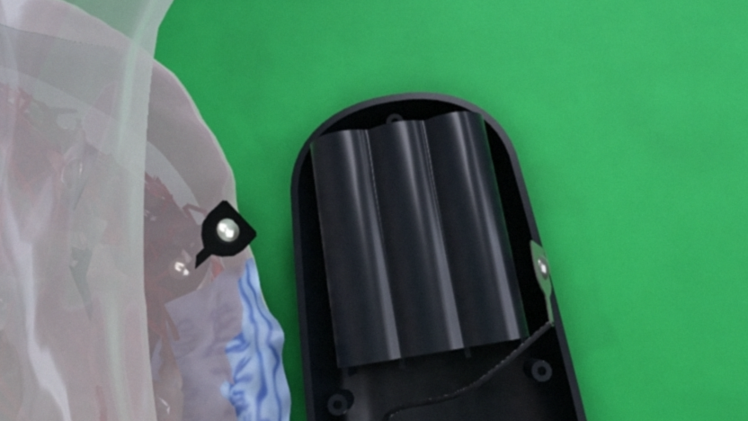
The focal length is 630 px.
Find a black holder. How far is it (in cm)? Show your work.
Location: (394, 360)
Edges: (297, 304), (553, 290)
Size in pixels = √((553 − 297)² + (304 − 290)²) = 256 px
Real size ≈ 5.7 cm
Distance from the camera = focal length × real size / size in pixels = 630 × 5.7 / 256 = 14.0 cm
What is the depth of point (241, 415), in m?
0.13
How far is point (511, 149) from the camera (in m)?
0.15
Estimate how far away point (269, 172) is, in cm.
17.4
